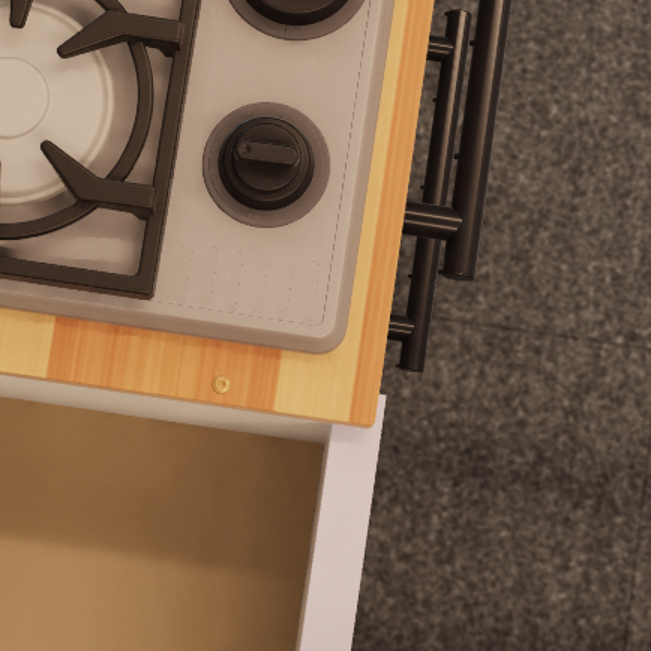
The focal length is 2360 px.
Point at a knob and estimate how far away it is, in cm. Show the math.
Pixel: (263, 168)
Edge pixels: (232, 129), (299, 197)
Apparent size = √((299 - 232)² + (197 - 129)²) = 95 px
True size ≈ 3.6 cm
Depth = focal length × true size / apparent size = 2360 × 3.6 / 95 = 89.4 cm
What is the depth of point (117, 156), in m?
0.893
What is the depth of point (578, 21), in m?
1.458
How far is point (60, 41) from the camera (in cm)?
89.4
